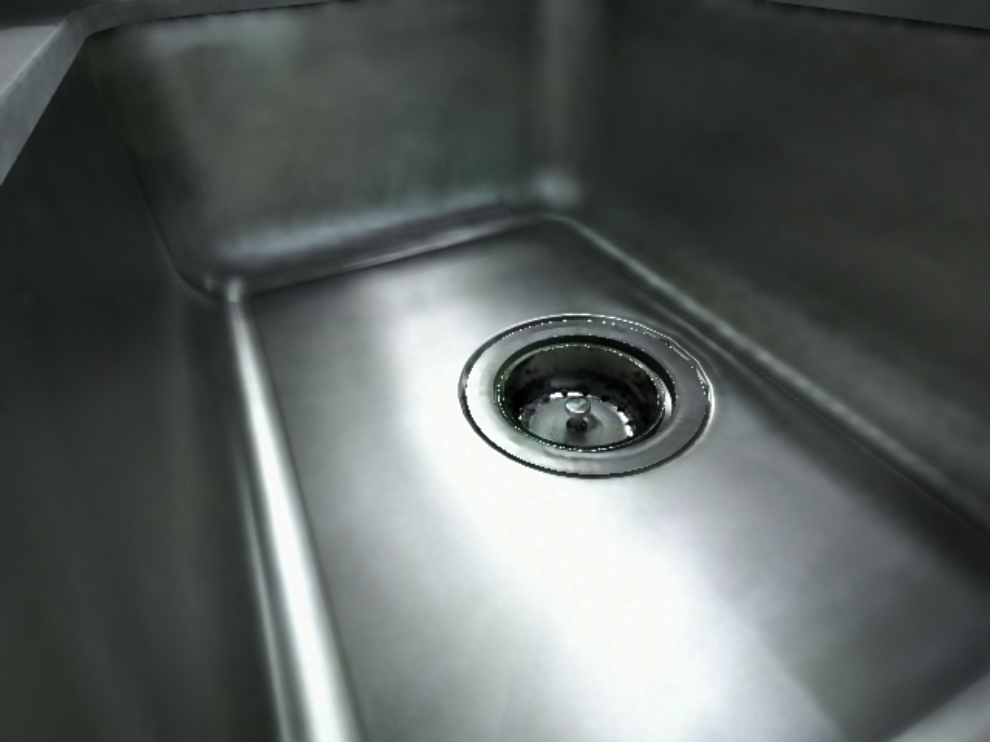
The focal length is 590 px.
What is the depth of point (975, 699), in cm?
16.2
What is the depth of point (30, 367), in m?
0.11
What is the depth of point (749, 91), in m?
0.27
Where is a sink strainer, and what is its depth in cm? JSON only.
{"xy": [548, 390], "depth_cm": 31.7}
